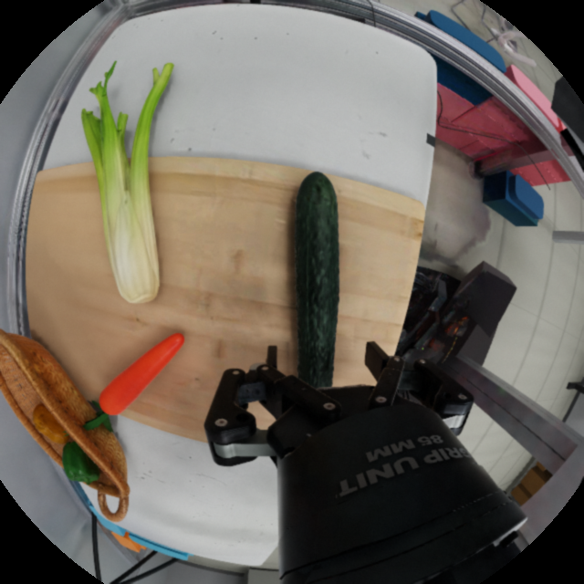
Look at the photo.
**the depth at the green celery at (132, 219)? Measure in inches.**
7.4 inches

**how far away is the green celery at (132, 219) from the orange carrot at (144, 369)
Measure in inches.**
6.2 inches

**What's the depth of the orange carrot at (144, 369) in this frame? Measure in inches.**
8.6 inches

